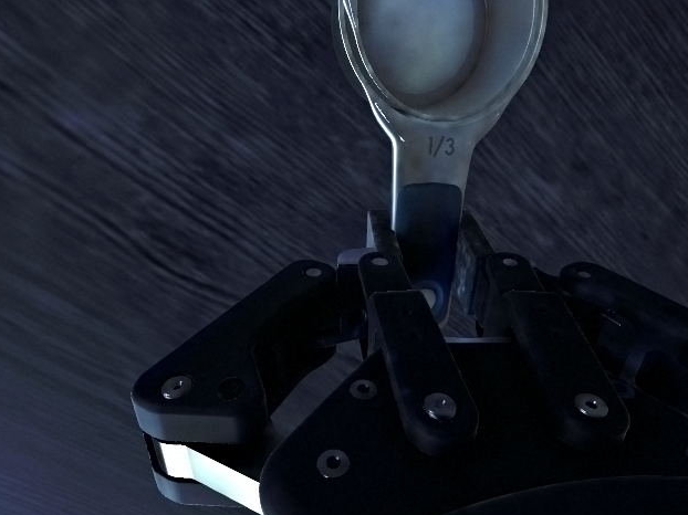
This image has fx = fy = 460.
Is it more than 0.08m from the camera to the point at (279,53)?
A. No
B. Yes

B

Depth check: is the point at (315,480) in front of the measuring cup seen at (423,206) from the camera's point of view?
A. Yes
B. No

A

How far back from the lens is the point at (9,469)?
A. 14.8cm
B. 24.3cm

B

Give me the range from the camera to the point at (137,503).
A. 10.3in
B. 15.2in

A

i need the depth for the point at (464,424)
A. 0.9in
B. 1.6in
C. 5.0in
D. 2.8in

D

